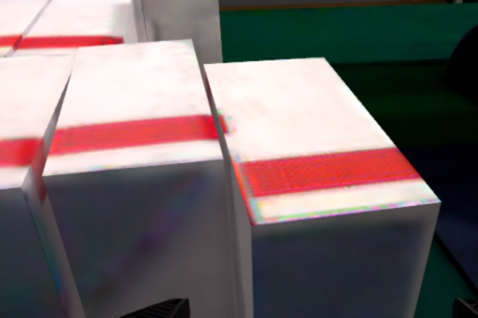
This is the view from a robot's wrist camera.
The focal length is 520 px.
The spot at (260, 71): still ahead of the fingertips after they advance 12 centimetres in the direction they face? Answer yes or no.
No
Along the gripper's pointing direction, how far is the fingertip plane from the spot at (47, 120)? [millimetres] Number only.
29
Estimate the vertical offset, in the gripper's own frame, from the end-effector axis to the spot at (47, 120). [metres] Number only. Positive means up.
0.060
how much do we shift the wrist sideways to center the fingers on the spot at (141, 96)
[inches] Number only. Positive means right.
-3.0
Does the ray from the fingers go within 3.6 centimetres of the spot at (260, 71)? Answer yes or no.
No
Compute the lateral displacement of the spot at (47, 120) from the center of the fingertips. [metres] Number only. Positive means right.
-0.113
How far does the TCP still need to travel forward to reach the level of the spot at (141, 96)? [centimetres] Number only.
4.3
